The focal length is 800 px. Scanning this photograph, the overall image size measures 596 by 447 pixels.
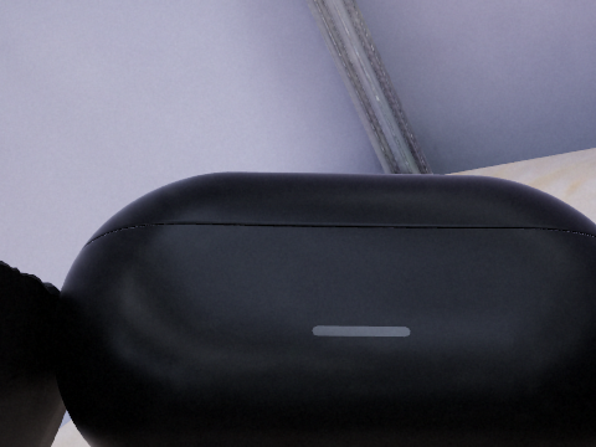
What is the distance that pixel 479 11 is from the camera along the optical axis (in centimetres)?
57.5

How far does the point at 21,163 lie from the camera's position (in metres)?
0.507

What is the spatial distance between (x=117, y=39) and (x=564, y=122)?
322mm

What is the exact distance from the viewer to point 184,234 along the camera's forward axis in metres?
0.087

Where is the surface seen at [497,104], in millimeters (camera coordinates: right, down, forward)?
(152, -91, 606)

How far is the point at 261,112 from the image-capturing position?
0.625 m

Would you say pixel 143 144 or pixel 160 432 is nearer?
pixel 160 432

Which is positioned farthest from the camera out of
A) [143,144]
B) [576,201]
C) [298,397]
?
[143,144]

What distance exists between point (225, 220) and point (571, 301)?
3.8 cm

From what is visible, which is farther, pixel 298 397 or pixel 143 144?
pixel 143 144

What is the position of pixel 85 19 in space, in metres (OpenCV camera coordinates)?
(-0.143, -0.137, 0.542)

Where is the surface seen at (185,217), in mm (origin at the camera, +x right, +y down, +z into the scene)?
(-12, -1, 89)

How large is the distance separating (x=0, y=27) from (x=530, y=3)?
34.9 cm

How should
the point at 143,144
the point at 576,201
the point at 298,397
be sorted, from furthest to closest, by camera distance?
1. the point at 143,144
2. the point at 576,201
3. the point at 298,397

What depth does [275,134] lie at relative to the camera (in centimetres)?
63.1

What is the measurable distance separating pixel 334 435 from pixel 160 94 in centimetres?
51.8

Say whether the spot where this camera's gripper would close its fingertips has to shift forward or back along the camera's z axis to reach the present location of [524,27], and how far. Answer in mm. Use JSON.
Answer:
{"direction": "forward", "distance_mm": 463}

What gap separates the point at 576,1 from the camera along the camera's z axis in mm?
521

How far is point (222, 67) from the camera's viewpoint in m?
0.607

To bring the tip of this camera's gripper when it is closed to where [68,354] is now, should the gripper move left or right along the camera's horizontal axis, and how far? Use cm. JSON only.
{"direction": "left", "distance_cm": 3.0}

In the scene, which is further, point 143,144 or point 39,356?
point 143,144

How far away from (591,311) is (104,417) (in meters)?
0.051

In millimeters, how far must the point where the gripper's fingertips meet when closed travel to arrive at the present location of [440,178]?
17

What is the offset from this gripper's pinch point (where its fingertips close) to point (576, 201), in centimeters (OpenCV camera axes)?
(14.4, -1.9, 33.3)

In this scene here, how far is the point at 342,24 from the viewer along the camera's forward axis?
0.641 metres

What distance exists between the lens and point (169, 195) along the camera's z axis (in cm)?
9.2
